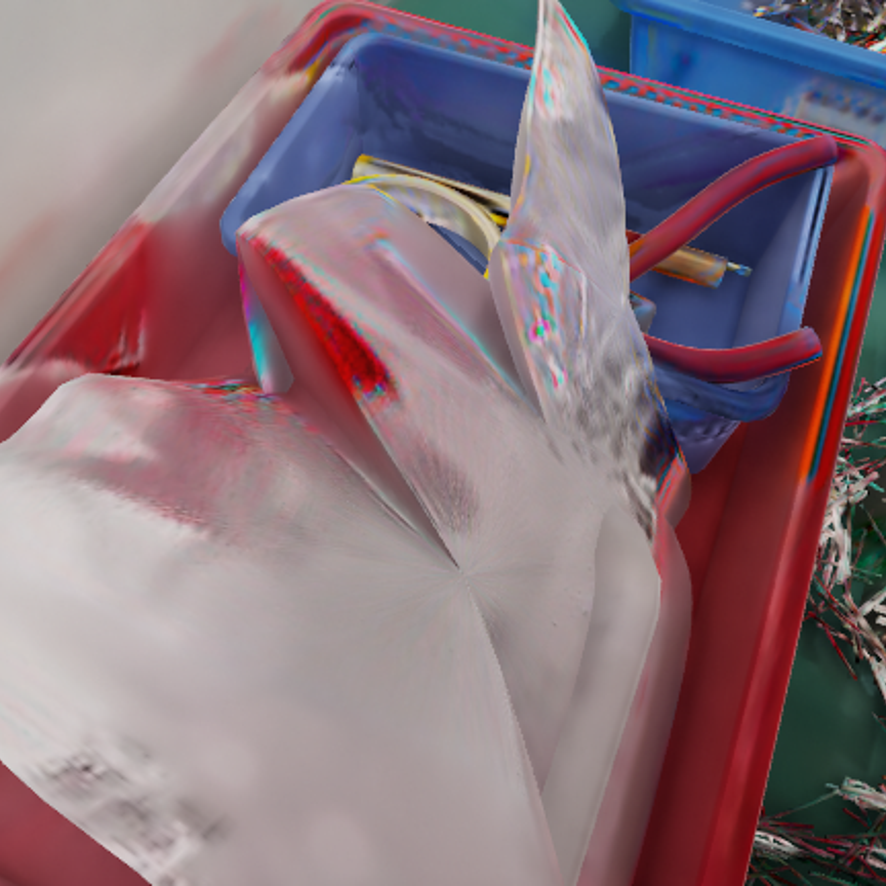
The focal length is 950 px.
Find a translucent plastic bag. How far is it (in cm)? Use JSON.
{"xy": [370, 640], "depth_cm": 20.7}
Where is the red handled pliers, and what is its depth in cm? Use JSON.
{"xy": [749, 177], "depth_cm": 34.8}
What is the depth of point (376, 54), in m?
0.410
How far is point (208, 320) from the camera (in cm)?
38.1
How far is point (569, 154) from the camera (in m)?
0.249
